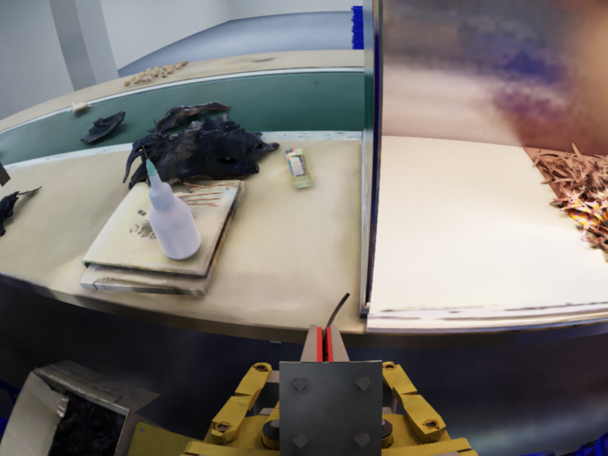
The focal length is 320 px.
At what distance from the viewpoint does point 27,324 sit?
1.103 meters

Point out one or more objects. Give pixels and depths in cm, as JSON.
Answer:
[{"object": "crumpled dark sheet", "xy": [5, 203], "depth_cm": 42.5}, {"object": "cardboard box", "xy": [24, 425], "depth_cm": 51.6}, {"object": "dark jagged sheets", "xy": [208, 138], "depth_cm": 39.8}]

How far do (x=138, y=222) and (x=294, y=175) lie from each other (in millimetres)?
204

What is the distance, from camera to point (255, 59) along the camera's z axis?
3.320ft

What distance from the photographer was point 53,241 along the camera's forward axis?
0.372 metres

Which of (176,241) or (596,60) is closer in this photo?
(176,241)

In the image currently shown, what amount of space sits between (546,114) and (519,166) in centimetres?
11.7

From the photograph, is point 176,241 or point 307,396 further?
point 176,241

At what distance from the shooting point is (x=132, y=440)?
54.3cm

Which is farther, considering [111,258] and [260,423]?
[111,258]

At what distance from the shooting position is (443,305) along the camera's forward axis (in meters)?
0.249

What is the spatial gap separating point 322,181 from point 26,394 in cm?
100.0

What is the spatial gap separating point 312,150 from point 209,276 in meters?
0.261

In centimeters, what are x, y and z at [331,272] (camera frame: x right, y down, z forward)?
(2.6, 4.3, 29.8)

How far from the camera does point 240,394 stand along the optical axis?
0.386 feet

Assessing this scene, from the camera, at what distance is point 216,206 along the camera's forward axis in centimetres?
36.1

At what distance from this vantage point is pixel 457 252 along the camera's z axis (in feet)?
0.955

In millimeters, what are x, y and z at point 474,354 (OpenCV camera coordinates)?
(572, 428, 909)
